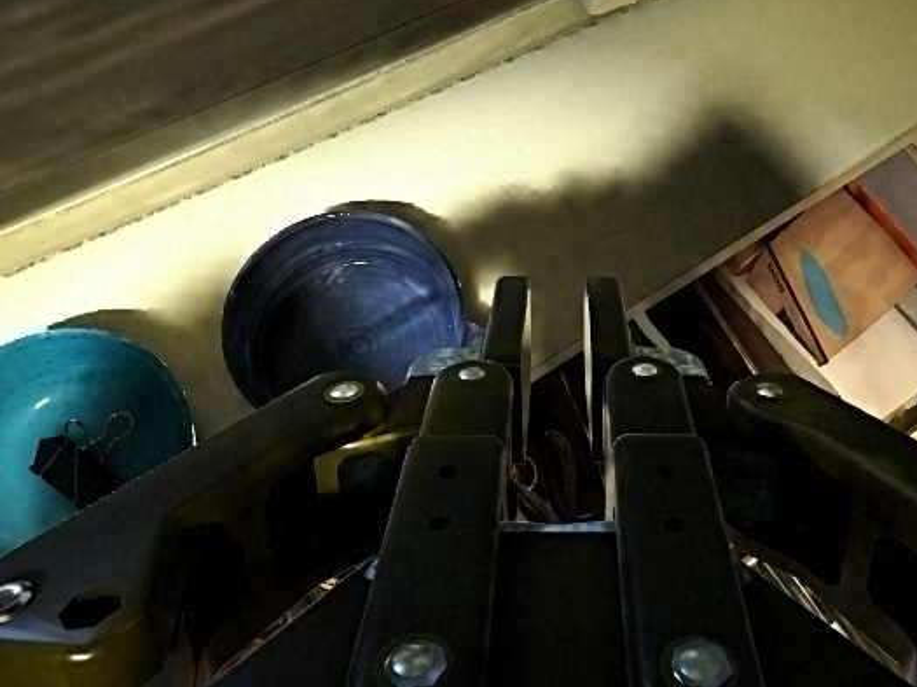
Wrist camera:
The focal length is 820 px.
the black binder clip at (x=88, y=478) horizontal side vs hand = left
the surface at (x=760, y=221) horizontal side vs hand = right
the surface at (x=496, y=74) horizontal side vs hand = left
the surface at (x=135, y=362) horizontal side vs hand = left
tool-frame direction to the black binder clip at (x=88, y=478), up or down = down
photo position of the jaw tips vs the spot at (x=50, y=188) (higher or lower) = lower
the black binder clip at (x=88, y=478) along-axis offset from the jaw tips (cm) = 14.3
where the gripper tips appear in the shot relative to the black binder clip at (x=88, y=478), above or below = above
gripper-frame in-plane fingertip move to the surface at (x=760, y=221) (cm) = right: 11.4; down: 7.9
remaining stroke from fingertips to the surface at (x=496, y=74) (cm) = 33.5
